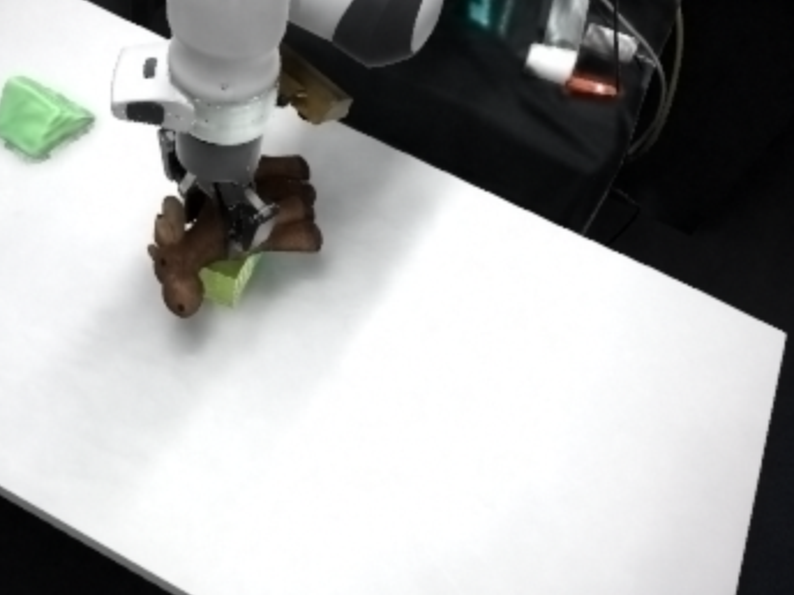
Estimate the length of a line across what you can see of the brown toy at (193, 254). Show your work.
Physical size ≈ 7.1 cm
Edges: (152, 259), (223, 252)
Size in pixels = √((223 - 152)² + (259 - 252)²) = 71 px
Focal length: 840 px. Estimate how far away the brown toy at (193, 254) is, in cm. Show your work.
Distance from the camera = focal length · physical size / size in pixels = 840 · 7.1 / 71 = 84.0 cm
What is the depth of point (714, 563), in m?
0.831
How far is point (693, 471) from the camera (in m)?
0.882
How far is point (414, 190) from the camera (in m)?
1.031
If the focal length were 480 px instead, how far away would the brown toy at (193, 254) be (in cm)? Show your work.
Distance from the camera = focal length · physical size / size in pixels = 480 · 7.1 / 71 = 48.0 cm
